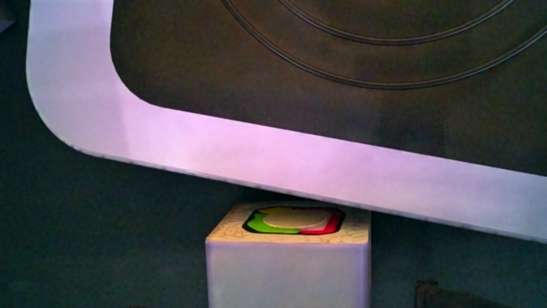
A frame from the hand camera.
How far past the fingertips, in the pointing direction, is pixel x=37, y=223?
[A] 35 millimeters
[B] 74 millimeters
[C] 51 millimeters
[C] 51 millimeters
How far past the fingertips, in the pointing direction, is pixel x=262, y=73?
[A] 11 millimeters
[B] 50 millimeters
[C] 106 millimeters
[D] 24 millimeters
[A] 11 millimeters
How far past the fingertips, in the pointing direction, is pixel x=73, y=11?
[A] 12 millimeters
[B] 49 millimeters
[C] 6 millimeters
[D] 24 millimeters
[D] 24 millimeters
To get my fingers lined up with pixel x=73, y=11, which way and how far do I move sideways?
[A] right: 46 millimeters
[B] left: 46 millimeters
[B] left: 46 millimeters
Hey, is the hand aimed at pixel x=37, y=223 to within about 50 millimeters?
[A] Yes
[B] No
[B] No
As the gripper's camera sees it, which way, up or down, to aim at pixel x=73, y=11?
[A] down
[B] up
[B] up
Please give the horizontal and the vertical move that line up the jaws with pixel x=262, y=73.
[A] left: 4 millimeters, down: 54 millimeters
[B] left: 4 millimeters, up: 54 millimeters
[B] left: 4 millimeters, up: 54 millimeters
